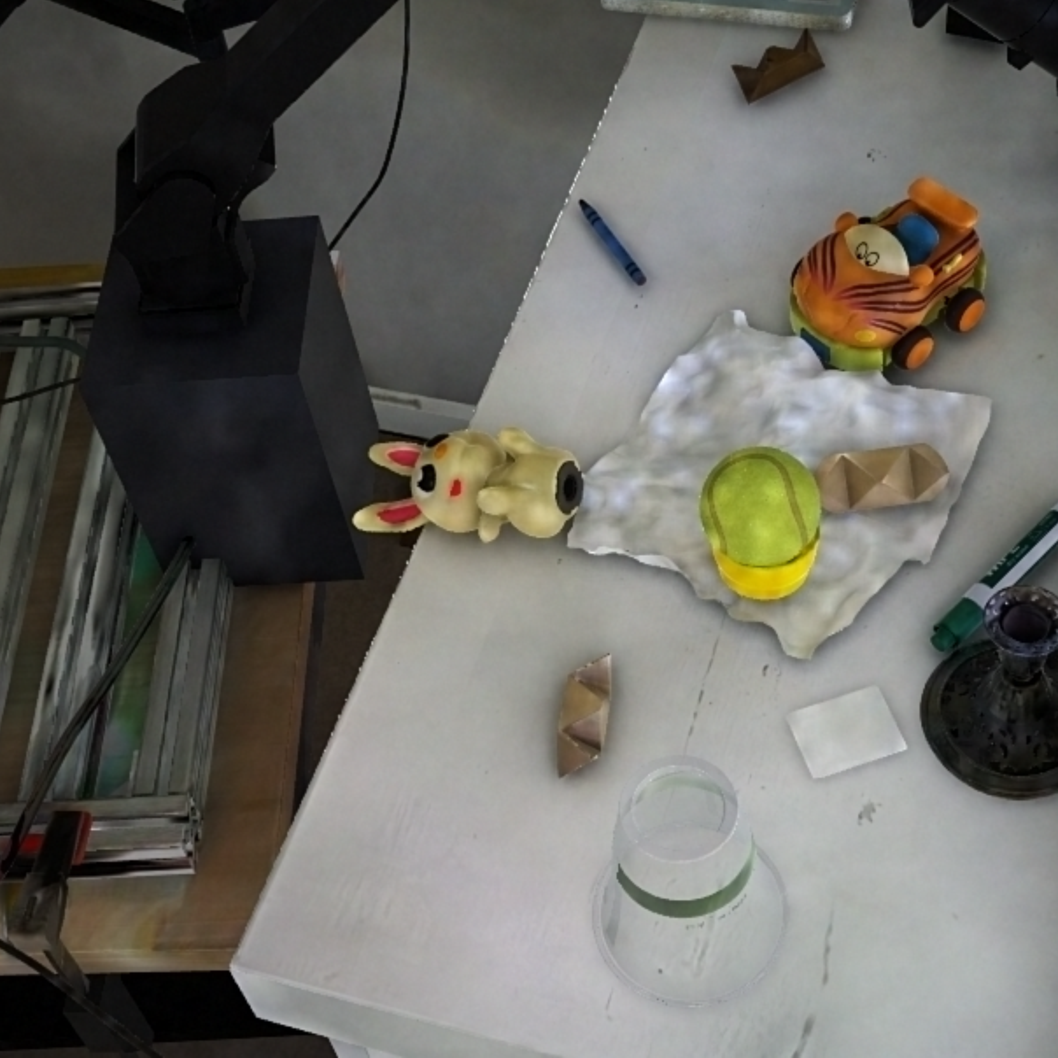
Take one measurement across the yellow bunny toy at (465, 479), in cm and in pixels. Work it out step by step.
Real size ≈ 5.6 cm
Endpoints: (463, 431), (469, 530)
Apparent size = sqrt((469 - 463)^2 + (530 - 431)^2) = 99 px
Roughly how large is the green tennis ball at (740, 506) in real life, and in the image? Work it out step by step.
Real size ≈ 6.2 cm
Endpoints: (698, 506), (819, 506)
Apparent size = 819 - 698 = 121 px
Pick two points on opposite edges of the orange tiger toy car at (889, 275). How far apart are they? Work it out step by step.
Real size ≈ 9.0 cm
Endpoints: (844, 213), (933, 336)
Apparent size = sqrt((933 - 844)^2 + (336 - 213)^2) = 152 px
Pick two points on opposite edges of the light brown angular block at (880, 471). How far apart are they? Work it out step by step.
Real size ≈ 3.2 cm
Endpoints: (877, 448), (885, 505)
Apparent size = sqrt((885 - 877)^2 + (505 - 448)^2) = 58 px
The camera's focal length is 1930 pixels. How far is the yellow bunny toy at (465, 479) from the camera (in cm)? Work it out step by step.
Distance = focal length * real size / apparent size = 1930 * 5.6 / 99 = 109.2 cm
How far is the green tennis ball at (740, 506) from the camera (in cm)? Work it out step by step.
Distance = focal length * real size / apparent size = 1930 * 6.2 / 121 = 98.9 cm
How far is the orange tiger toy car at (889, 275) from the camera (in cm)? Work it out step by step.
Distance = focal length * real size / apparent size = 1930 * 9.0 / 152 = 114.3 cm
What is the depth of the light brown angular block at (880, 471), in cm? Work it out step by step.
Distance = focal length * real size / apparent size = 1930 * 3.2 / 58 = 106.5 cm
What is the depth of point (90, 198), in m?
2.41
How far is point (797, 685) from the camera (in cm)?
101.1
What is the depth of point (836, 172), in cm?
125.8
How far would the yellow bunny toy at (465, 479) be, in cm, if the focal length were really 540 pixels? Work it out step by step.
Distance = focal length * real size / apparent size = 540 * 5.6 / 99 = 30.5 cm
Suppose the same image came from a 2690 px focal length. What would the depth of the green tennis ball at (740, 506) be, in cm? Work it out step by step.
Distance = focal length * real size / apparent size = 2690 * 6.2 / 121 = 137.8 cm
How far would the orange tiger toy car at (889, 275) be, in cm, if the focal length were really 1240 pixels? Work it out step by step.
Distance = focal length * real size / apparent size = 1240 * 9.0 / 152 = 73.4 cm
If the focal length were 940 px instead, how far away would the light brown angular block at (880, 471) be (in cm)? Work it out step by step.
Distance = focal length * real size / apparent size = 940 * 3.2 / 58 = 51.9 cm
